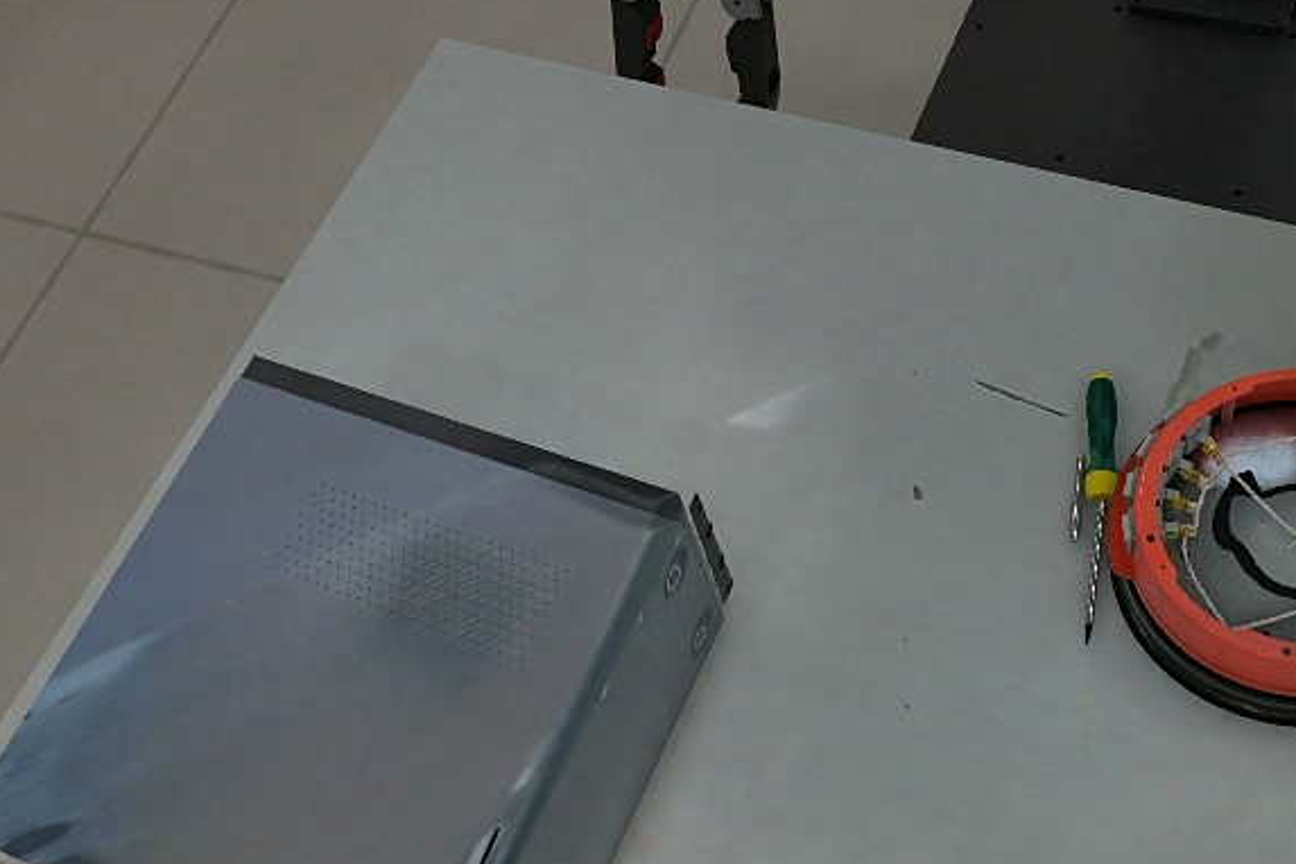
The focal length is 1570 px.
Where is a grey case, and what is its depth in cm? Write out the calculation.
Pixel: (487, 697)
Endpoints: (131, 545), (624, 838)
Apparent size = √((624 − 131)² + (838 − 545)²) = 573 px
Real size ≈ 37.9 cm
Distance from the camera = focal length × real size ÷ apparent size = 1570 × 37.9 ÷ 573 = 103.8 cm
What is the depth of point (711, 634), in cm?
109.8
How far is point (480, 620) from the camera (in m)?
0.976
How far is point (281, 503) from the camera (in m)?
1.040
